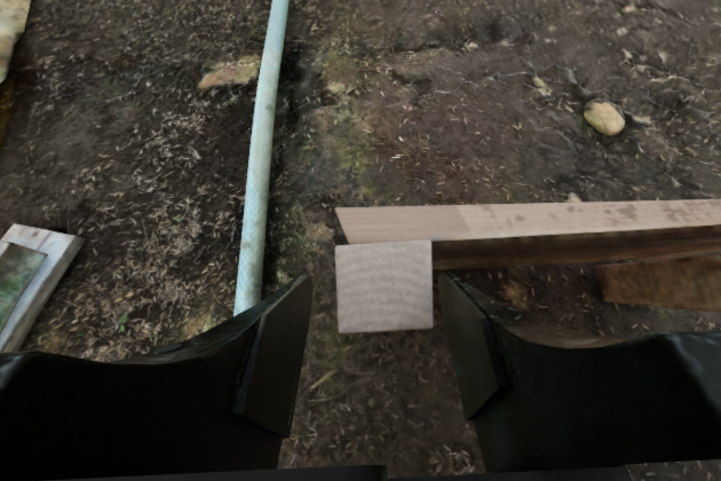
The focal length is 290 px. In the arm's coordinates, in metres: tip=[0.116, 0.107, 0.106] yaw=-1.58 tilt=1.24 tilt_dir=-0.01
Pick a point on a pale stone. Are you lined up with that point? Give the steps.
Pale stone: pixel (610, 113)
Spot straight below the gripper: (377, 310)
Gap right in the image: about 0.321 m
Gap up in the image: about 0.252 m
Image right, in the arm's axes = (cos(yaw), sin(yaw)) = (cos(-1.58), sin(-1.58)) = (-0.009, -1.000)
Image up, in the arm's axes = (-sin(yaw), cos(yaw)) = (1.000, -0.009)
Move = gap right * image right + gap up * image up = 0.321 * (-0.009, -1.000) + 0.252 * (1.000, -0.009) = (0.249, -0.323) m
New position = tip + move = (0.116, 0.107) + (0.249, -0.323) = (0.365, -0.216) m
Distance to move = sqrt(0.249^2 + (-0.323)^2) = 0.408 m
Lined up (within 0.02 m)? 0.408 >= 0.02, so no
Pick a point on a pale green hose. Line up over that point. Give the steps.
Pale green hose: pixel (275, 44)
Spot straight below the gripper: (377, 310)
Gap right in the image: about -0.130 m
Gap up in the image: about 0.369 m
Image right, in the arm's axes = (cos(yaw), sin(yaw)) = (cos(-1.58), sin(-1.58)) = (-0.009, -1.000)
Image up, in the arm's axes = (-sin(yaw), cos(yaw)) = (1.000, -0.009)
Move = gap right * image right + gap up * image up = -0.130 * (-0.009, -1.000) + 0.369 * (1.000, -0.009) = (0.370, 0.127) m
New position = tip + move = (0.116, 0.107) + (0.370, 0.127) = (0.486, 0.234) m
Distance to move = sqrt(0.370^2 + 0.127^2) = 0.391 m
Lined up before the move (within 0.02 m)? 0.391 >= 0.02, so no
